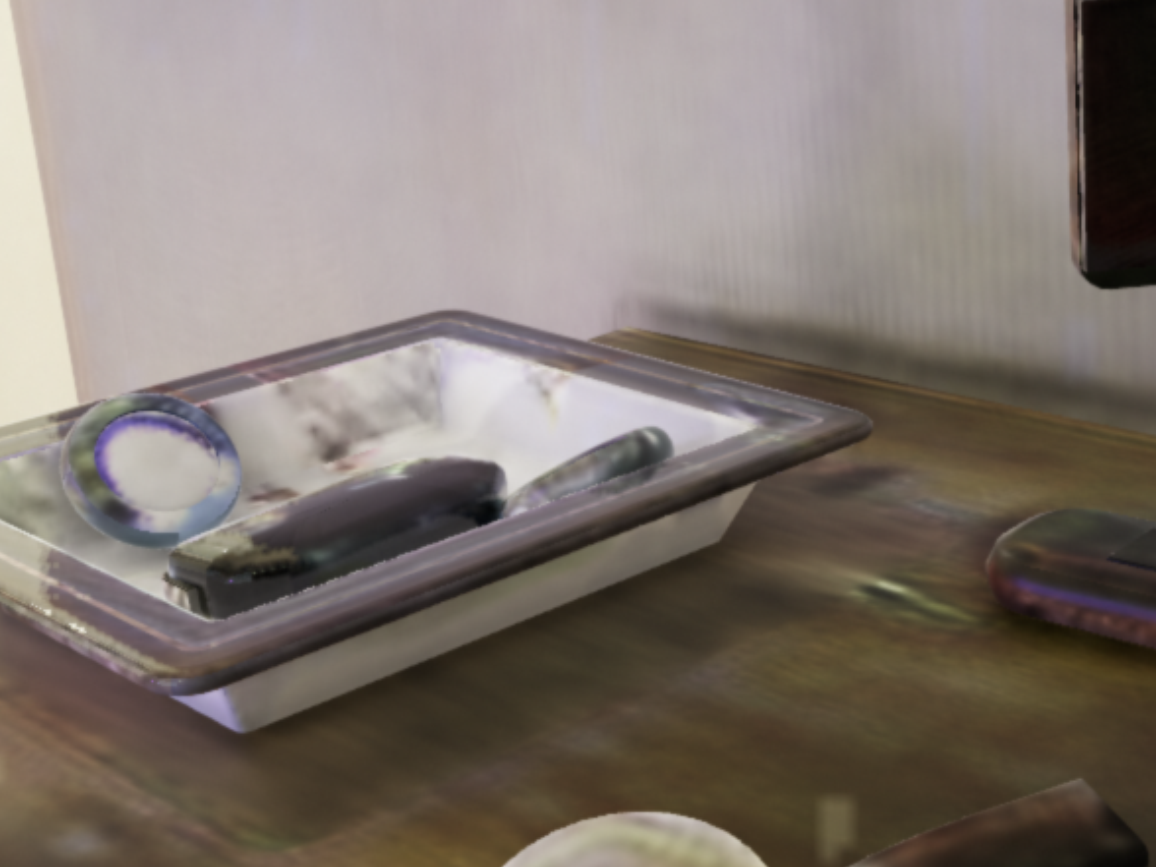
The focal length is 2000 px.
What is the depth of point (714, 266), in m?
0.544
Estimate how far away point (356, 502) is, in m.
0.383
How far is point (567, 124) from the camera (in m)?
0.564
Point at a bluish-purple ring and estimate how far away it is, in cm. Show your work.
Pixel: (164, 457)
Edges: (60, 470), (241, 470)
Span in the image = 241 - 60 = 181 px
True span: about 3.6 cm
Distance = focal length * true span / span in the image = 2000 * 3.6 / 181 = 39.8 cm
